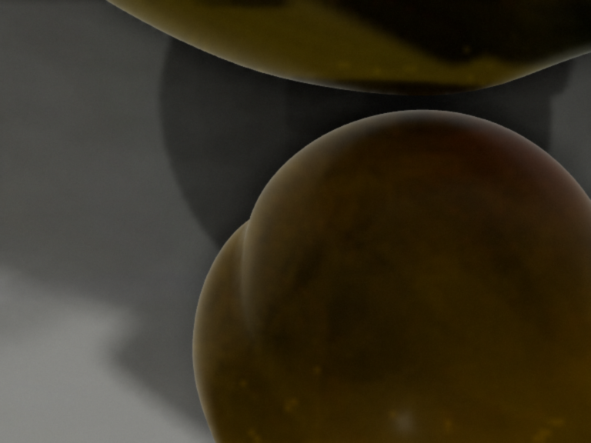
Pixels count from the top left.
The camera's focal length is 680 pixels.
**Could you work out the distance between pixel (378,316) and pixel (292,312) (centimetres)? Digits only.**
1.0

**What depth does the camera see pixel (378,316) at (centimetres)? Digits only.**
7.0

**If you measured from the camera, how much farther would pixel (138,137) be than pixel (292,312) (centimetres)? Digits only.**
3.7

